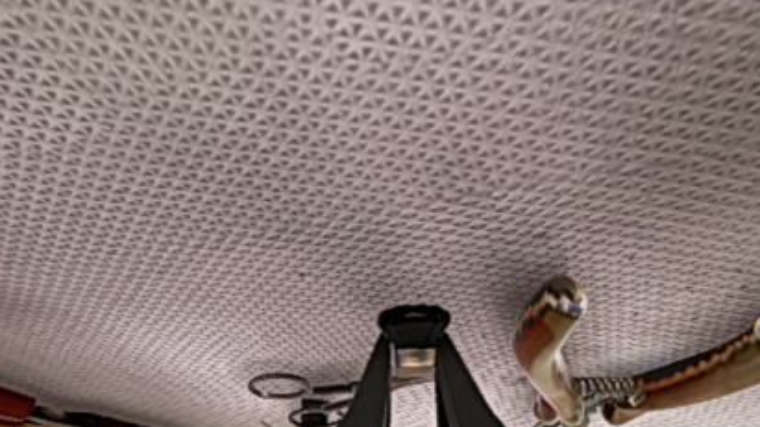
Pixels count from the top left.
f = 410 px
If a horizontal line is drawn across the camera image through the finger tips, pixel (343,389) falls below it.
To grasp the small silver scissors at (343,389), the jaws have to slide left.
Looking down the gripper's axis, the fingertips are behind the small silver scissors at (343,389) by 0.6in.
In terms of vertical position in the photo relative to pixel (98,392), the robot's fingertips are further up.
